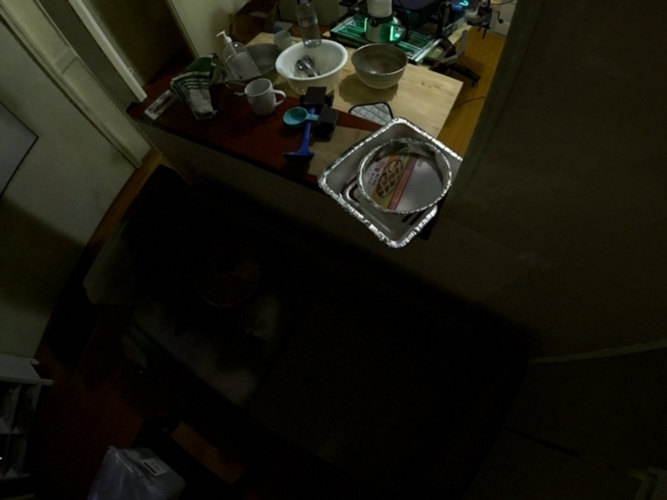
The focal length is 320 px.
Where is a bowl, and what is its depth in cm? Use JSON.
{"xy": [388, 60], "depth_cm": 112.8}
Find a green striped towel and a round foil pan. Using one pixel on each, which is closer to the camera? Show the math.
Green striped towel: at (213, 69), depth ~ 87.2 cm
Round foil pan: at (408, 163), depth ~ 78.5 cm
Depths: 78.5 < 87.2
Answer: round foil pan
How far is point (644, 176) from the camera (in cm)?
30.3
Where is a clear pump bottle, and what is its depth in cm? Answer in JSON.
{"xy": [236, 51], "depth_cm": 106.3}
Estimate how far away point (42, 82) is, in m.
1.217
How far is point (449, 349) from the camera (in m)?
1.206
